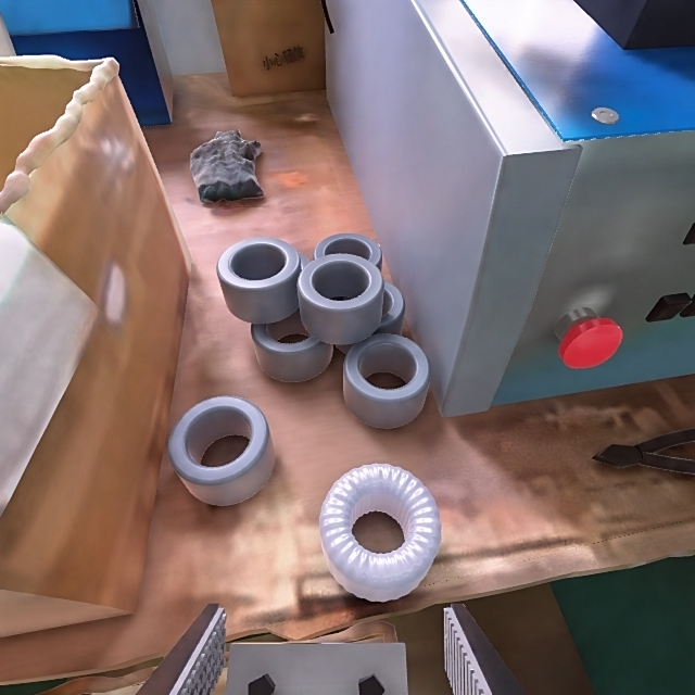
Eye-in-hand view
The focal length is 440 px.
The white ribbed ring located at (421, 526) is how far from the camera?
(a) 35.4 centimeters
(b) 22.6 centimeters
b
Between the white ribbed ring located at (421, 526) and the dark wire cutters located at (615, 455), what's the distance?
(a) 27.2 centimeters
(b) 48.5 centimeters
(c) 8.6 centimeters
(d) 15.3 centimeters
d
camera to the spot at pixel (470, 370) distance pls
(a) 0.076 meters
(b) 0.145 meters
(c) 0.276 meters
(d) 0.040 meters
c
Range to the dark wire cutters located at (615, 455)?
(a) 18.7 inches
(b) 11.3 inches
b
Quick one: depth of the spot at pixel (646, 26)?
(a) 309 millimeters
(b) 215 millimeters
b
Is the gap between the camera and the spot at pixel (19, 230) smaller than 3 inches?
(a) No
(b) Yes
a
